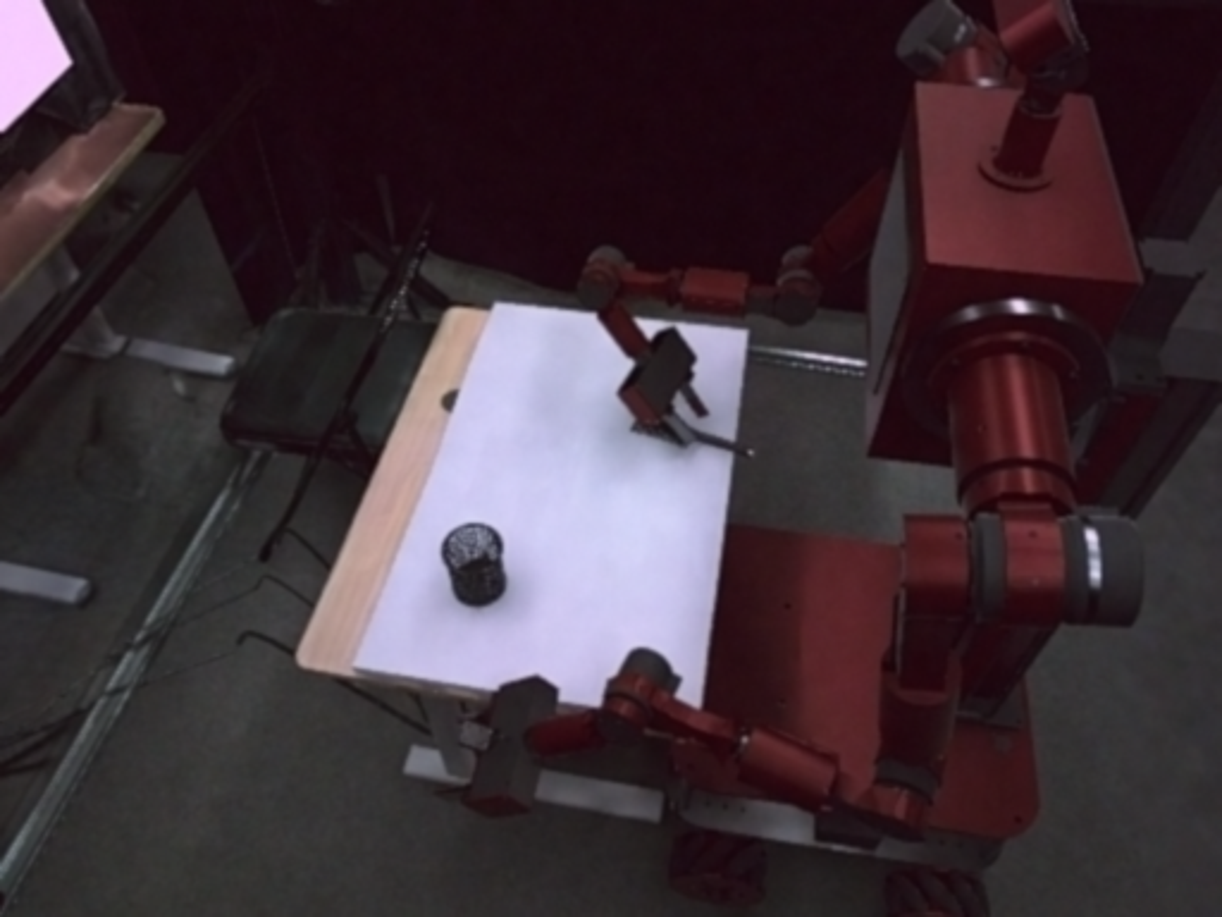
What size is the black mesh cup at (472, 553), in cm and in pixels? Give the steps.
Physical span ≈ 12.4 cm
Edge pixels: (470, 523), (476, 606)
Span in pixels = √((476 − 470)² + (606 − 523)²) = 83 px
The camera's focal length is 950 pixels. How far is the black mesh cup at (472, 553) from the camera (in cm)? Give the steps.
Distance from the camera = focal length × physical span ÷ span in pixels = 950 × 12.4 ÷ 83 = 141.9 cm
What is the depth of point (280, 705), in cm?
200.7
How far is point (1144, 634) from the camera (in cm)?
209.8
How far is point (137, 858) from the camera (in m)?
1.813
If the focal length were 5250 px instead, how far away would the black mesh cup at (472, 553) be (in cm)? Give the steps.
Distance from the camera = focal length × physical span ÷ span in pixels = 5250 × 12.4 ÷ 83 = 784.3 cm
